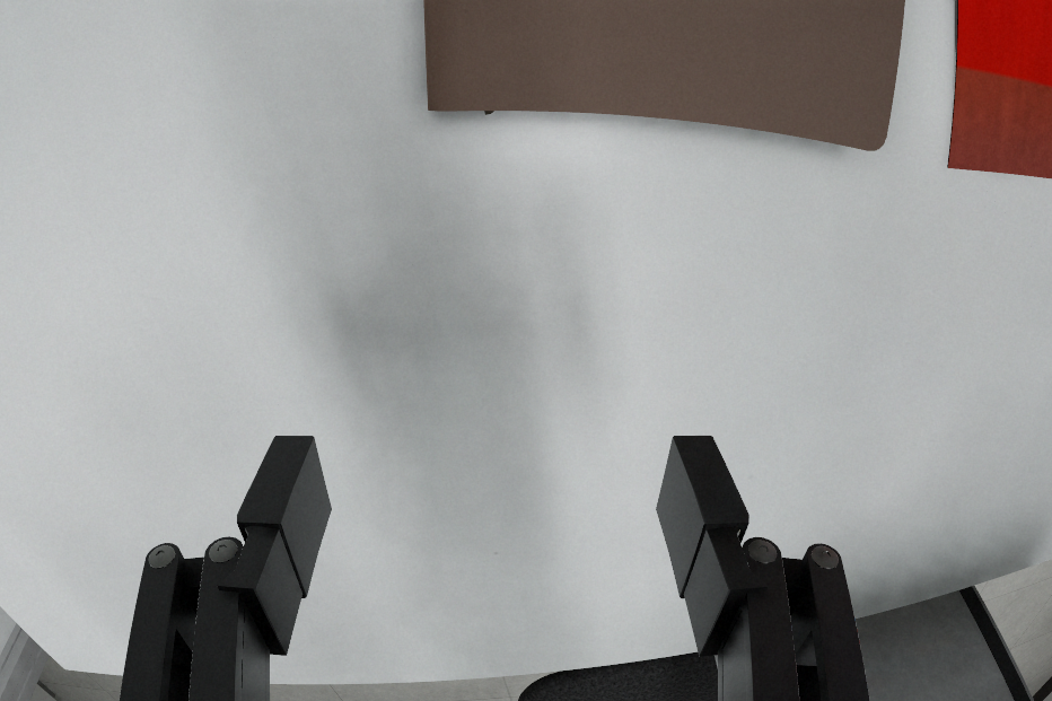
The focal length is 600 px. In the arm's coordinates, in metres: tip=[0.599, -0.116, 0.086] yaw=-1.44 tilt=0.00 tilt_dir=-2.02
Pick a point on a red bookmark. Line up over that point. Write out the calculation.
Red bookmark: pixel (1034, 49)
Going straight down, the gripper lands at: (494, 237)
Offset right in the image ≈ 0.216 m
Offset up in the image ≈ 0.109 m
Image right, in the arm's axes = (cos(yaw), sin(yaw)) = (cos(-1.44), sin(-1.44)) = (0.130, -0.991)
Image up, in the arm's axes = (-sin(yaw), cos(yaw)) = (0.991, 0.130)
Move = offset right · image right + offset up · image up = 0.216 · (0.130, -0.991) + 0.109 · (0.991, 0.130) = (0.136, -0.200) m
Goal = tip + move = (0.599, -0.116) + (0.136, -0.200) = (0.735, -0.316) m
Length of the move = √(0.136² + (-0.200)²) = 0.242 m
Lined up before moving (within 0.02 m)? 0.242 ≥ 0.02, so no
